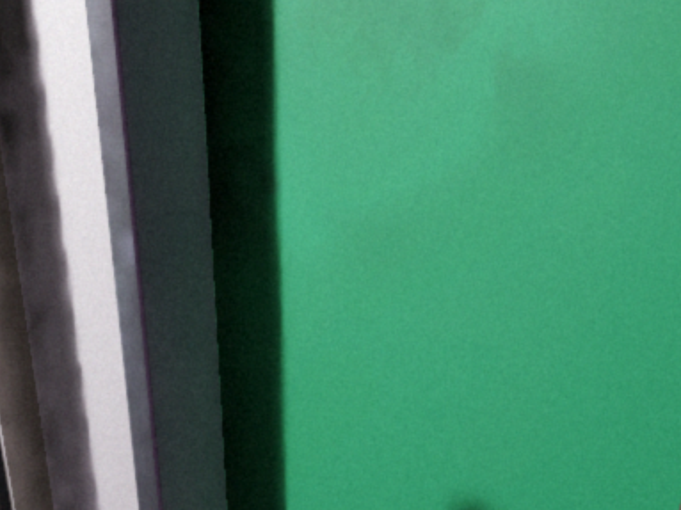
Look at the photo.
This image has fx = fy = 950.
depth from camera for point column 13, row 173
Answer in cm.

23.4

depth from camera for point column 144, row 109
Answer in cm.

18.5

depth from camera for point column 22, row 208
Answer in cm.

23.7

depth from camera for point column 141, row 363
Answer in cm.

19.7

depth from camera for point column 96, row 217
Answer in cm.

23.7

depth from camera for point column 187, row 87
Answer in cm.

20.8

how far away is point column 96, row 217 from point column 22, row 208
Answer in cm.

1.9

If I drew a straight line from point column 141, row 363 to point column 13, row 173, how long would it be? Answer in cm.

6.9

